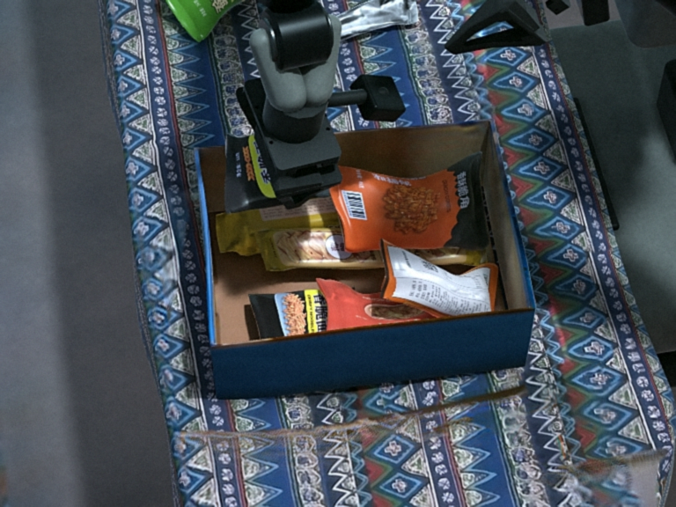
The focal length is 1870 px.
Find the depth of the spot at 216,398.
Depth: 186 cm.
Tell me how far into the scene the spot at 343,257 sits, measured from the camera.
About 191 cm.
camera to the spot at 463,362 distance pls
I'd estimate 186 cm.
